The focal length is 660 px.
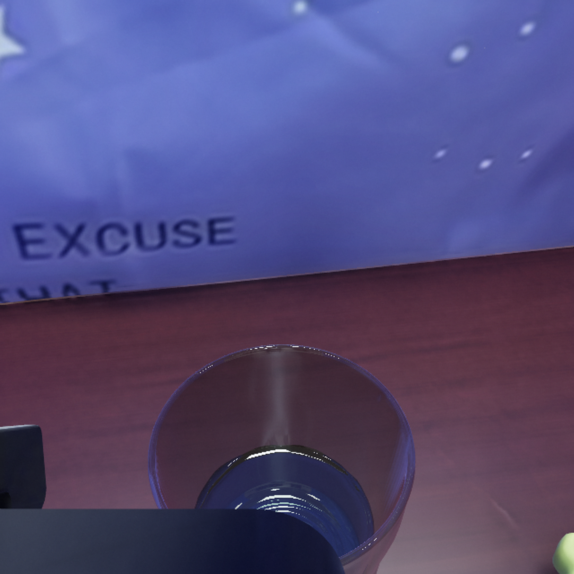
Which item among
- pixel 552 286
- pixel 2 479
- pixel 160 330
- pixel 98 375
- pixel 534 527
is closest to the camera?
pixel 2 479

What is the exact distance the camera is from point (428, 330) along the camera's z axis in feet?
1.17

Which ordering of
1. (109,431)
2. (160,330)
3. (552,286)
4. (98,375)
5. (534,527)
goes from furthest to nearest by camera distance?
(552,286) → (160,330) → (98,375) → (109,431) → (534,527)

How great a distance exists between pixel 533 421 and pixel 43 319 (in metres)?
0.26

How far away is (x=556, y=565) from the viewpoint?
0.24 meters

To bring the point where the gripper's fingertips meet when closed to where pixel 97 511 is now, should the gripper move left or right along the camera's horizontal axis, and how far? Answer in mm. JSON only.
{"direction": "left", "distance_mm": 17}

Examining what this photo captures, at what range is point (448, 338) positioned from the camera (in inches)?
13.83

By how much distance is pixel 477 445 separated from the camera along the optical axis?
304 millimetres

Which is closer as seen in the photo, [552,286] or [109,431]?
[109,431]

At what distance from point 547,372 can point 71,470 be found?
0.23 meters

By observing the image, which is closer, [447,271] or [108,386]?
[108,386]

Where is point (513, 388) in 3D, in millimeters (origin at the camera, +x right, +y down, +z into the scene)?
(112, 50, 327)

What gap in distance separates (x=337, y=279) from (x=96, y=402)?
0.494ft

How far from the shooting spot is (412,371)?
1.099 feet

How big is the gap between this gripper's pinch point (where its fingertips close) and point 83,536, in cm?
8.5

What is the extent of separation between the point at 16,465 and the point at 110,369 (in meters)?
0.23

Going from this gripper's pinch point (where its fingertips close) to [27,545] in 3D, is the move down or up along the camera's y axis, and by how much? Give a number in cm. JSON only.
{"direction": "up", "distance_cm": 1.6}

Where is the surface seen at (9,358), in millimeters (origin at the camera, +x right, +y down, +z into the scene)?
(-144, 37, 342)

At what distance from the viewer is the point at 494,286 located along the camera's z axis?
380 millimetres

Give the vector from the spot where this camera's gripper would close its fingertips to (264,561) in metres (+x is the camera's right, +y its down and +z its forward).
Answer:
(-0.007, -0.017, -0.085)

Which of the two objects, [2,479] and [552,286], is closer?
[2,479]

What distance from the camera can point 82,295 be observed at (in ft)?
1.23

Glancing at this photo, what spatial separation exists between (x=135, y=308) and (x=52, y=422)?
80 mm

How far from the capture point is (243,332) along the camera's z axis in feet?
1.16

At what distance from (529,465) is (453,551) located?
5.7 centimetres

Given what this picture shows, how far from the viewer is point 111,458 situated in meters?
0.30

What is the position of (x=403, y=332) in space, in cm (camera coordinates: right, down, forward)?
(6.2, 2.4, 35.5)
